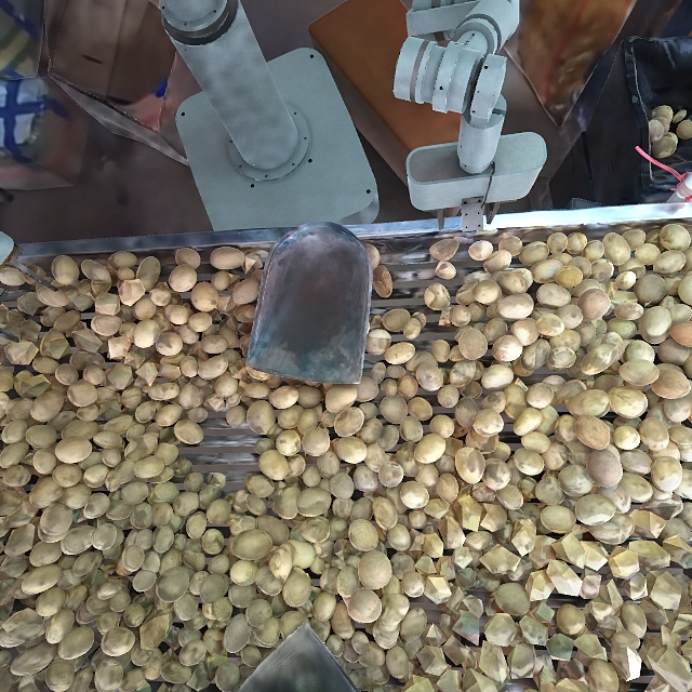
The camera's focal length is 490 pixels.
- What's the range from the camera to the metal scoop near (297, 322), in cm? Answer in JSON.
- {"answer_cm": 81.5}
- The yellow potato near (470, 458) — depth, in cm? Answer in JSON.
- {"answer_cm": 73.0}
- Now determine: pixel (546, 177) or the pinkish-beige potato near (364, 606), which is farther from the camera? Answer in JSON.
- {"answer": "pixel (546, 177)"}
